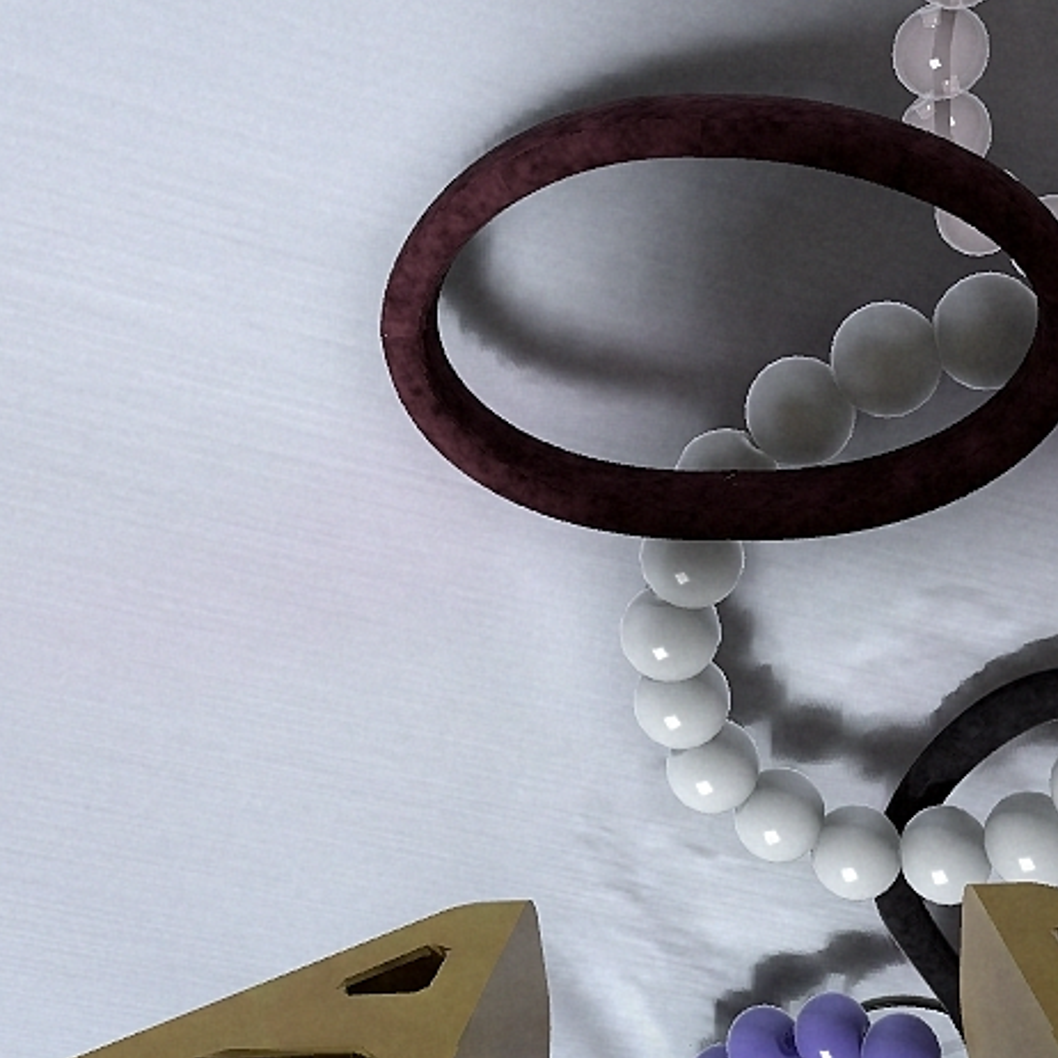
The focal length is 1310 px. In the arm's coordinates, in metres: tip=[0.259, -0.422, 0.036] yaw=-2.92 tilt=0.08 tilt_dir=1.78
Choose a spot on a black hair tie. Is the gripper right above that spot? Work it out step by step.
Black hair tie: at (1013, 701)
Where the gripper would land: (729, 593)
Error right in the picture ≈ 0.029 m
Error up in the picture ≈ -0.018 m
Picture right, in the arm's axes = (cos(yaw), sin(yaw)) = (cos(-2.92), sin(-2.92)) = (-0.976, -0.220)
Picture up, in the arm's axes = (-sin(yaw), cos(yaw)) = (0.220, -0.976)
Move = error right · picture right + error up · picture up = 0.029 · (-0.976, -0.220) + (-0.018) · (0.220, -0.976) = (-0.032, 0.011) m
Target = tip + move = (0.259, -0.422) + (-0.032, 0.011) = (0.227, -0.411) m
Distance to move = √((-0.032)² + 0.011²) = 0.034 m
Lined up (within 0.02 m)? 0.034 ≥ 0.02, so no
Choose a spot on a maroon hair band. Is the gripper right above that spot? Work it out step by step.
Maroon hair band: at (427, 365)
Where the gripper would land: (729, 593)
Error right in the picture ≈ -0.025 m
Error up in the picture ≈ 0.028 m
Picture right, in the arm's axes = (cos(yaw), sin(yaw)) = (cos(-2.92), sin(-2.92)) = (-0.976, -0.220)
Picture up, in the arm's axes = (-sin(yaw), cos(yaw)) = (0.220, -0.976)
Move = error right · picture right + error up · picture up = -0.025 · (-0.976, -0.220) + 0.028 · (0.220, -0.976) = (0.031, -0.022) m
Target = tip + move = (0.259, -0.422) + (0.031, -0.022) = (0.290, -0.444) m
Distance to move = √(0.031² + (-0.022)²) = 0.038 m
Lined up (within 0.02 m)? 0.038 ≥ 0.02, so no
